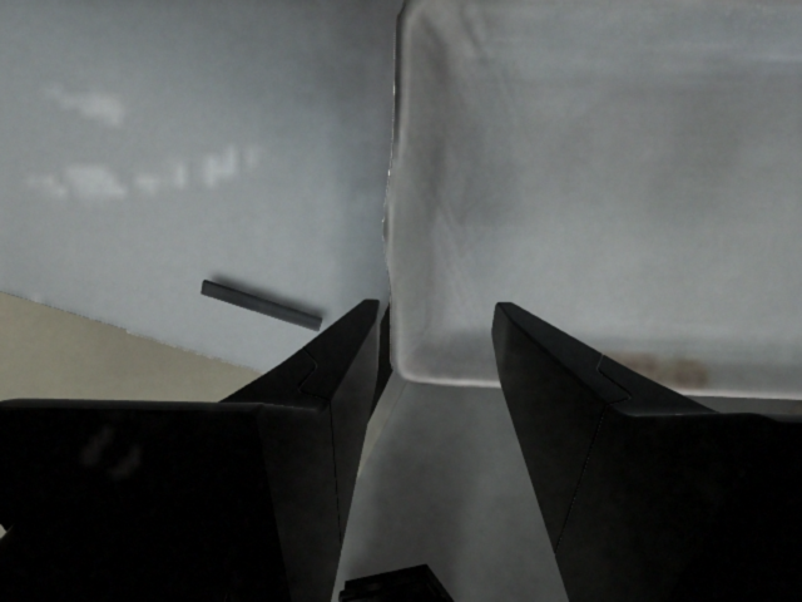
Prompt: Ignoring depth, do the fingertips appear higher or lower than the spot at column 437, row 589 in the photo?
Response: higher

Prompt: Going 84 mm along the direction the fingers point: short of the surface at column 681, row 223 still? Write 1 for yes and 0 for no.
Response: 0

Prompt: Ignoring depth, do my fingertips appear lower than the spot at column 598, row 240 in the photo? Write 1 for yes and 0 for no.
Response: 1

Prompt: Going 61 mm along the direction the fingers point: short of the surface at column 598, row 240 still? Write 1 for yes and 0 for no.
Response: 0

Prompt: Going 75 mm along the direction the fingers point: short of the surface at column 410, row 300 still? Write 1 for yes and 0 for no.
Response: 0

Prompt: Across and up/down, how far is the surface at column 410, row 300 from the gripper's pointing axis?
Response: left: 6 mm, down: 15 mm

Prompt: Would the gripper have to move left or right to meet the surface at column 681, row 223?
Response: right

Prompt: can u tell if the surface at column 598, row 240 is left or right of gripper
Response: right

